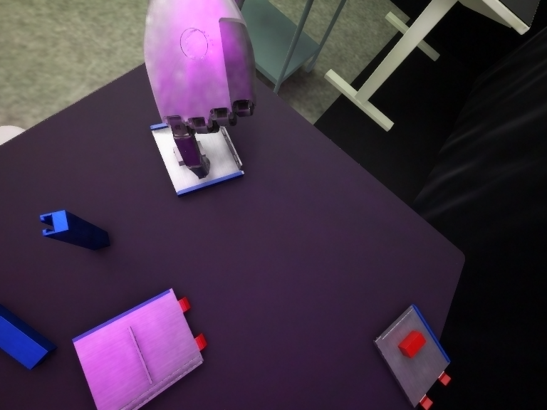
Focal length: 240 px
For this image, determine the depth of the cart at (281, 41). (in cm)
128.7
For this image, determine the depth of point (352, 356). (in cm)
30.5
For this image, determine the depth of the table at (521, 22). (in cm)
85.3
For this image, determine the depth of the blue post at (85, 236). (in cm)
21.2
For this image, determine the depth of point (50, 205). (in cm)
26.4
